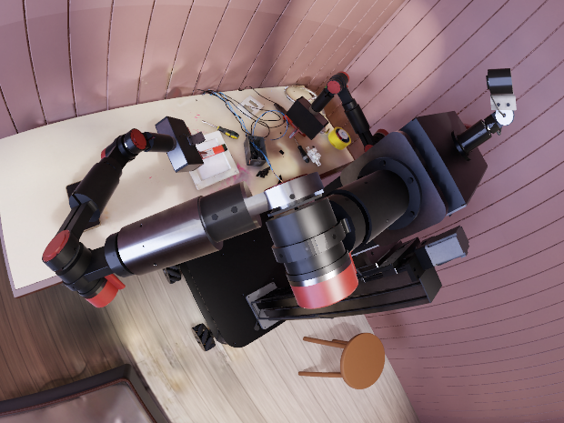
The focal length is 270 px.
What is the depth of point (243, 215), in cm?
27.5
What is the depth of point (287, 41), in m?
0.985
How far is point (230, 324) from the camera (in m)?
1.114
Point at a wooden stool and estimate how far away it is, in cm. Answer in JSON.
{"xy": [361, 373], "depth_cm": 110.2}
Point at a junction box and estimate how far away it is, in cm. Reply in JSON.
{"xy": [258, 161], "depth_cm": 95.4}
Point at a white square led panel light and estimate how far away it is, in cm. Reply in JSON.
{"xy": [228, 168], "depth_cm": 92.3}
